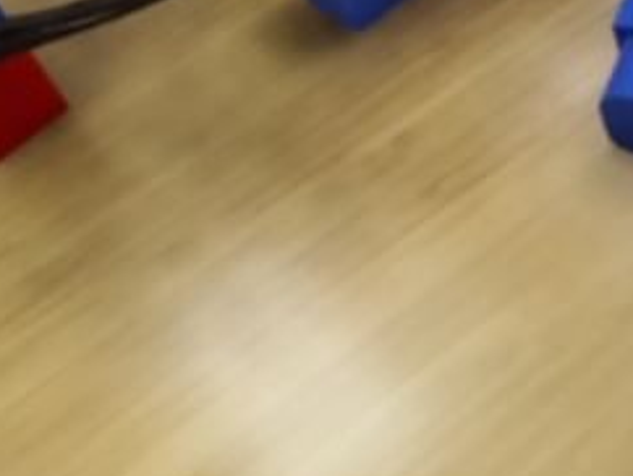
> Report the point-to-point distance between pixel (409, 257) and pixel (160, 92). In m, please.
Roughly 0.125 m.
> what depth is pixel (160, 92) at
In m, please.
Roughly 0.366 m.
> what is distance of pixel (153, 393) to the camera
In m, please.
Roughly 0.286 m.
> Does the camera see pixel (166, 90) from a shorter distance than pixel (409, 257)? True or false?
False.
